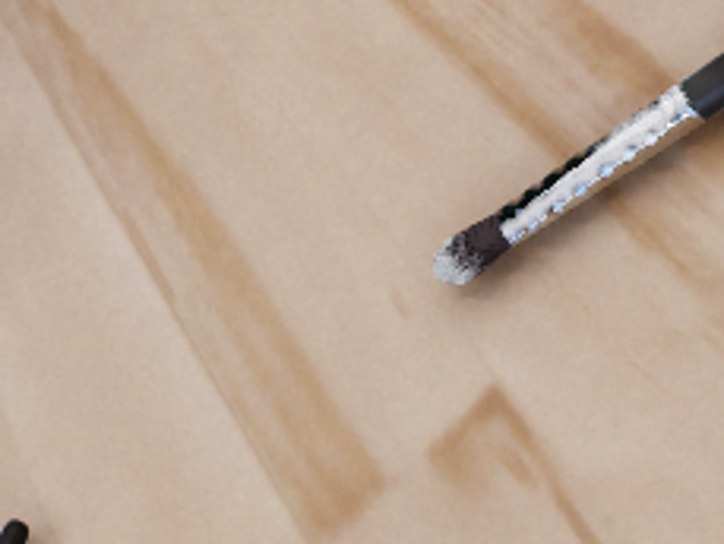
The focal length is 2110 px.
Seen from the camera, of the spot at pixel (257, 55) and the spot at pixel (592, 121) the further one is the spot at pixel (257, 55).
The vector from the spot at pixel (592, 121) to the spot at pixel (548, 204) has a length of 2.2cm.
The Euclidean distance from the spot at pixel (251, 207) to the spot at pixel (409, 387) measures 6.9cm.
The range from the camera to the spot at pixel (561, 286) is 36.0cm.
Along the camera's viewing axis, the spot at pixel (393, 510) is 35.7cm out.
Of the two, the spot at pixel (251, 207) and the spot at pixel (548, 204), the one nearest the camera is the spot at pixel (548, 204).
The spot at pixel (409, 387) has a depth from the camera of 37.0cm.
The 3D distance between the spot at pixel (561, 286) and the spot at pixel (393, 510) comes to 4.7cm.
